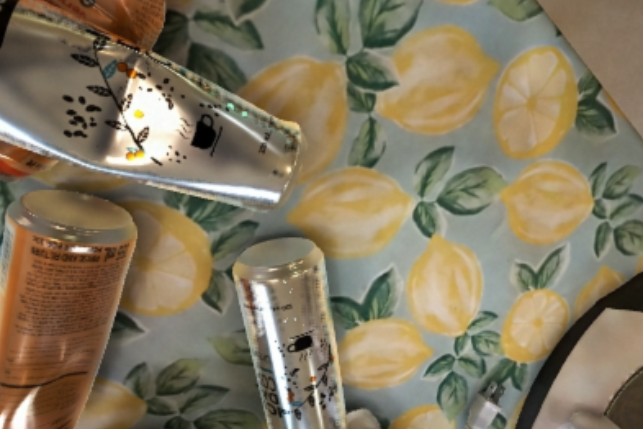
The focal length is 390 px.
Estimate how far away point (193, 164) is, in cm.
18.6
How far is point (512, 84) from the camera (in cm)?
28.0
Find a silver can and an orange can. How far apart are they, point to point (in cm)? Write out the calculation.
Silver can: at (275, 280), depth ≈ 21.8 cm
Orange can: at (41, 398), depth ≈ 20.8 cm
Difference across the image ≈ 13.8 cm
Depth difference = 21.8 - 20.8 = 1.0 cm
Distance = sqrt(difference across the image^2 + depth difference^2) = sqrt(13.8^2 + 1.0^2) = 13.8 cm
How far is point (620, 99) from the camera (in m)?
1.196
